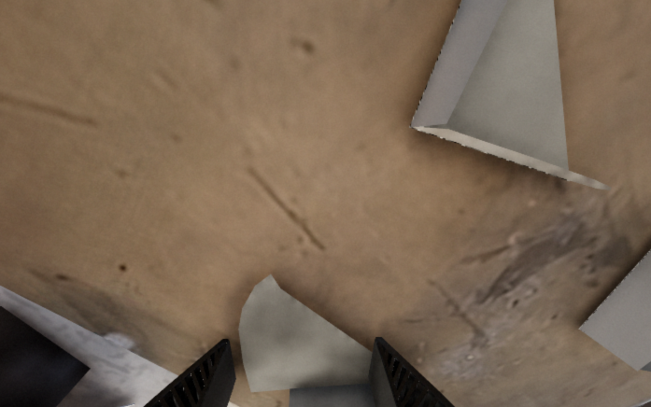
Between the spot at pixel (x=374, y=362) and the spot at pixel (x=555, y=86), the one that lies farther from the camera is the spot at pixel (x=374, y=362).
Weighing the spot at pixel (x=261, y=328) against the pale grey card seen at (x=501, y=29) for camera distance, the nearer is the pale grey card seen at (x=501, y=29).
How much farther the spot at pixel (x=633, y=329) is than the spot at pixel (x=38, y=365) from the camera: 2 cm.
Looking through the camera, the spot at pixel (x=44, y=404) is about 7 cm away.
